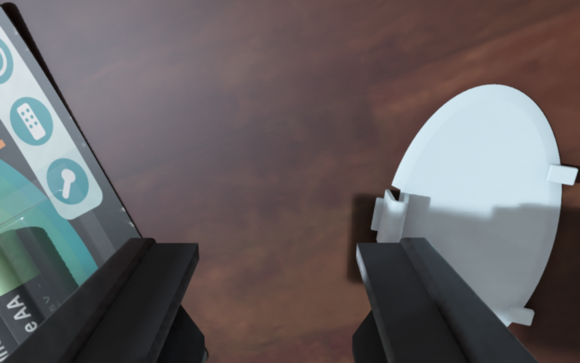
Operator: How far off is pixel 352,36 from the hand's fingertips?
Robot: 0.06 m
Operator: Robot, is pixel 22,60 under 0.07 m from your finger tips?
Robot: no
Operator: Pixel 501,21: offset from the fingertips, in the hand frame?
Robot: right 0.05 m, up 0.05 m, forward 0.03 m
